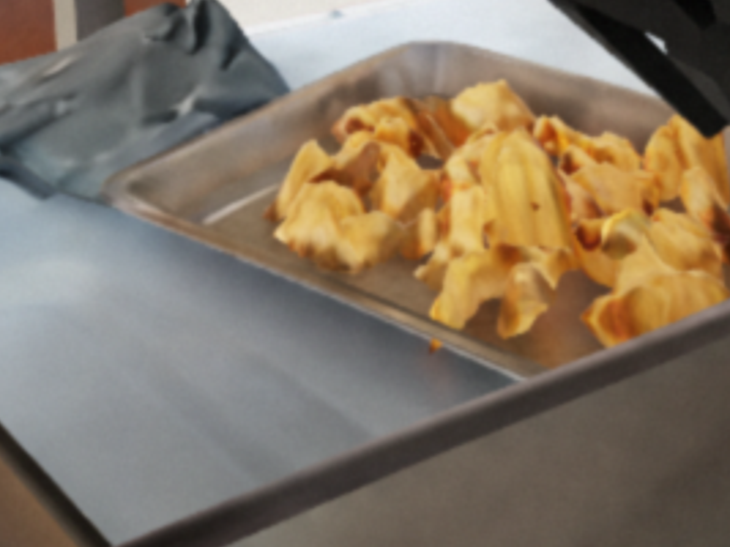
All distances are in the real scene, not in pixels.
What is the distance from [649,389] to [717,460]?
39mm

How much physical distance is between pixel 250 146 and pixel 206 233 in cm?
10.9

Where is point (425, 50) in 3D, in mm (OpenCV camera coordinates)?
(32, -120, 801)

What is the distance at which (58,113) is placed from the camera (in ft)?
2.406

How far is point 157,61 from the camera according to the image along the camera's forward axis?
29.55 inches

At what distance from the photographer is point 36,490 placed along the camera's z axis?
0.442 metres

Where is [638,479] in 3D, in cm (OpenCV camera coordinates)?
(7.4, 5.6, 41.0)

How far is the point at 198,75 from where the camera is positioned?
750mm

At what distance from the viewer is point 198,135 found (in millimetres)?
700

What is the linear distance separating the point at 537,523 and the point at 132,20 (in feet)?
1.588

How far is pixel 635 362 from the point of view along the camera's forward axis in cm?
40.9

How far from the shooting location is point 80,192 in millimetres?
682

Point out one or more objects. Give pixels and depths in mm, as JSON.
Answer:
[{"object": "dark grey cloth", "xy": [97, 86], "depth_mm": 746}]

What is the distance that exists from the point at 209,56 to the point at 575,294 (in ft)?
0.825

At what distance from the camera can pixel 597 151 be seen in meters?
0.710
